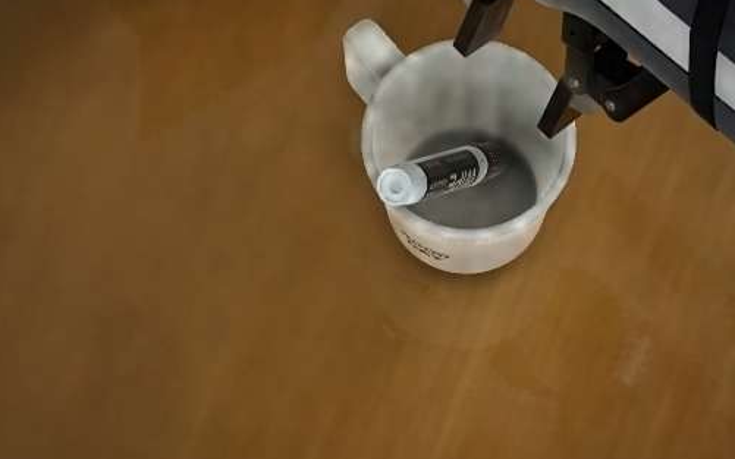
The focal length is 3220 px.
Kindly provide the distance between pixel (523,399) and pixel (119,247). Give it in metres. Roughly is fine.
0.2

Give me the depth of the marker seen at (390,185). Give it in metres. Roughly is fine.
1.4

Is pixel (256,329) at less than 2.5 m from the camera? (Y/N)
Y

camera to pixel (602,247) distance pls
Give it in metres. Roughly is fine.
1.5

Depth estimate for pixel (119,247), please. Give it in metres. Roughly is fine.
1.5

